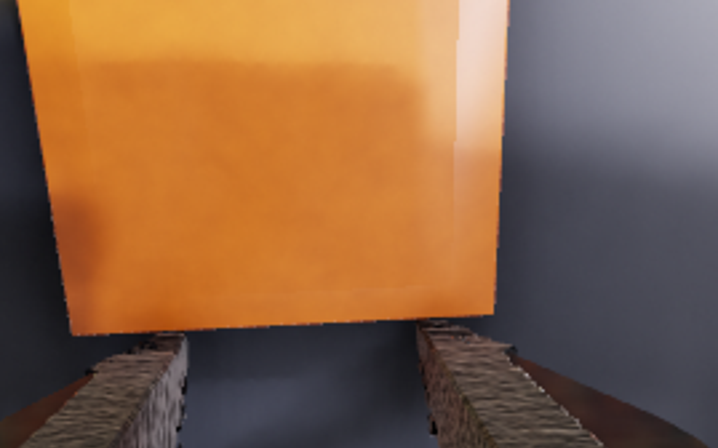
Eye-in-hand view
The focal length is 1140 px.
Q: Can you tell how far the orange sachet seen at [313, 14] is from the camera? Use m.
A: 0.150
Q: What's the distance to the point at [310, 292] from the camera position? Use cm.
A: 16.8
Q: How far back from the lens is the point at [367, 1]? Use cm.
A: 14.9
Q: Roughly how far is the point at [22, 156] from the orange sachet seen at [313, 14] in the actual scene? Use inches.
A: 1.8
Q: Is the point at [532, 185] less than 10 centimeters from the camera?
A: no
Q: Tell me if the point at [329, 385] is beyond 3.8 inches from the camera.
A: yes
